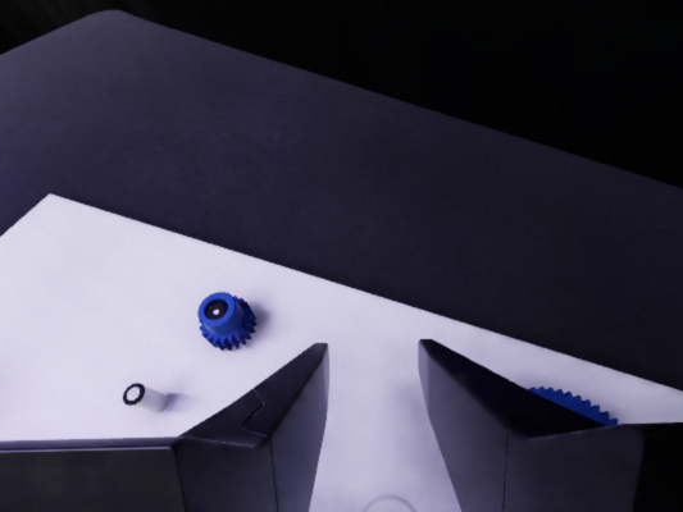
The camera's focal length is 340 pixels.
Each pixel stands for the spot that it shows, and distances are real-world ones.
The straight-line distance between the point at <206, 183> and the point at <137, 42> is 22.5 centimeters.
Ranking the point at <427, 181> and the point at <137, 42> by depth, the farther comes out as the point at <137, 42>.
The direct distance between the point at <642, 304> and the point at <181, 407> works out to 21.3 centimeters.
